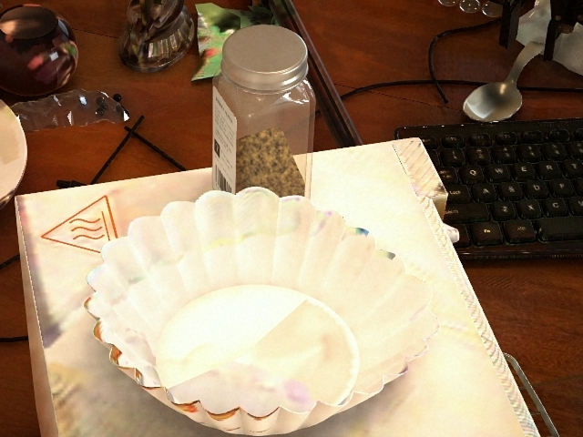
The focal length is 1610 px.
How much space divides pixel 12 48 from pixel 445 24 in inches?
14.36

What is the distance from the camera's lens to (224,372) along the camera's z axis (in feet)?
2.550

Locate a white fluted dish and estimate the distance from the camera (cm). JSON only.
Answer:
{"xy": [250, 262], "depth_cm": 82.2}

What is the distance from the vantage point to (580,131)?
121.2 cm

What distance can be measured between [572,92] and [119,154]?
1.194ft

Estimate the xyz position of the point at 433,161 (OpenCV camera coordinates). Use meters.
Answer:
(0.104, -0.042, 1.181)

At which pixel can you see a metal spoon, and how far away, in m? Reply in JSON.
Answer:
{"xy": [503, 106], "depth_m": 1.261}

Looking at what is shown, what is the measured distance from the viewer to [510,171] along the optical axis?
1182 mm

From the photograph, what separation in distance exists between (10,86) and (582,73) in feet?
1.477

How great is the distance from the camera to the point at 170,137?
1.222 meters

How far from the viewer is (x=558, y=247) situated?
3.713 feet

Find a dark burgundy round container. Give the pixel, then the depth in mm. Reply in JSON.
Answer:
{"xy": [49, 60], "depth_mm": 1219}

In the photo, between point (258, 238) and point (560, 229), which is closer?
point (258, 238)

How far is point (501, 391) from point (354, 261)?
99 millimetres

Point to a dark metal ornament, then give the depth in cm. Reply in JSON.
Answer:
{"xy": [157, 45], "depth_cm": 127.3}

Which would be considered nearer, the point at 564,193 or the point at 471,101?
the point at 564,193

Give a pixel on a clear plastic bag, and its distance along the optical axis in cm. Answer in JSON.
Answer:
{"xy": [69, 103], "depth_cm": 122.4}

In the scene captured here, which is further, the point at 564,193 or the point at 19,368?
the point at 564,193

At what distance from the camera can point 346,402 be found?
28.05 inches

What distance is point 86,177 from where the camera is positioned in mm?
1186

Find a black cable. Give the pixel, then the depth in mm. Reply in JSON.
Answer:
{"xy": [399, 82], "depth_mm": 1278}

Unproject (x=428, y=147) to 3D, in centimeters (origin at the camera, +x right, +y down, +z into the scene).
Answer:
(10.2, -5.3, 119.5)

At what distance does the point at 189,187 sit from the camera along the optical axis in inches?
34.51
